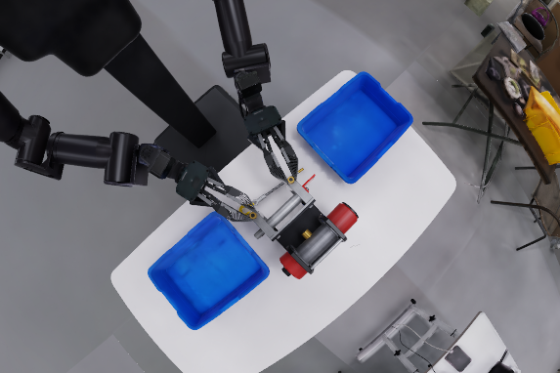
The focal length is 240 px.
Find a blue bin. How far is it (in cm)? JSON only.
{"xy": [332, 125], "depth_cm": 77.3}
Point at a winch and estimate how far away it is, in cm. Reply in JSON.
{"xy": [306, 252], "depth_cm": 52.8}
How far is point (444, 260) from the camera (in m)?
1.33
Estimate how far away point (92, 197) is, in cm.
152.6
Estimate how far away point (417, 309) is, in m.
1.16
